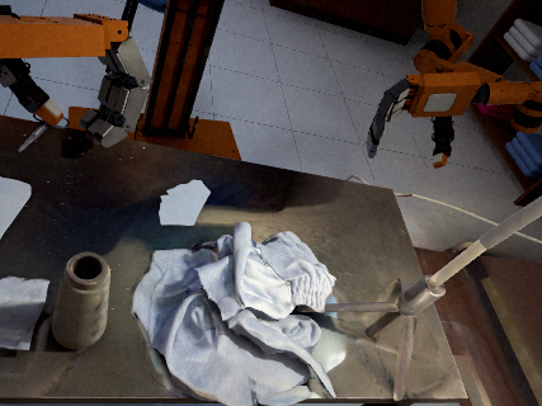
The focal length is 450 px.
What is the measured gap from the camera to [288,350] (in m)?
0.51

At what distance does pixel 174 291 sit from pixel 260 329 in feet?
0.39

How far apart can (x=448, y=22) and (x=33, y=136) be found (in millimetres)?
980

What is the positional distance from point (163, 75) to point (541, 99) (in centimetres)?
102.7

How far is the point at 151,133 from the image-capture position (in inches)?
59.83

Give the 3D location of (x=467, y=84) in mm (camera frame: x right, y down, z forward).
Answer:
(429, -259, 983)

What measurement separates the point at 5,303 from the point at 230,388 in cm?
25.6

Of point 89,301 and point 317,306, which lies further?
point 317,306

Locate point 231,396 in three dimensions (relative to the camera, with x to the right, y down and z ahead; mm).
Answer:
(-43, 214, 502)

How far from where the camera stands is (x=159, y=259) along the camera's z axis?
1.921 ft

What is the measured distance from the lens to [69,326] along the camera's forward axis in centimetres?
44.6

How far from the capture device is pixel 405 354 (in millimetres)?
565

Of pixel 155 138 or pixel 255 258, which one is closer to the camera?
pixel 255 258

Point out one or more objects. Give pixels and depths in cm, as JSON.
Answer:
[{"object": "thread cone", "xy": [80, 273], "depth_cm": 44.5}, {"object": "stand", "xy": [422, 292], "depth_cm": 53.9}, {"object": "fabric scrap", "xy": [24, 297], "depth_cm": 49.5}, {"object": "small silver scissors", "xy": [45, 126], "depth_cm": 66.4}]

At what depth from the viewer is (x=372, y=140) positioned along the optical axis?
0.98 m

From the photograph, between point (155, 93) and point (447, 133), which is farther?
point (155, 93)

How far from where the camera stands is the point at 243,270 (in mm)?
519

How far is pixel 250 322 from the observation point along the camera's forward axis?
0.50 meters
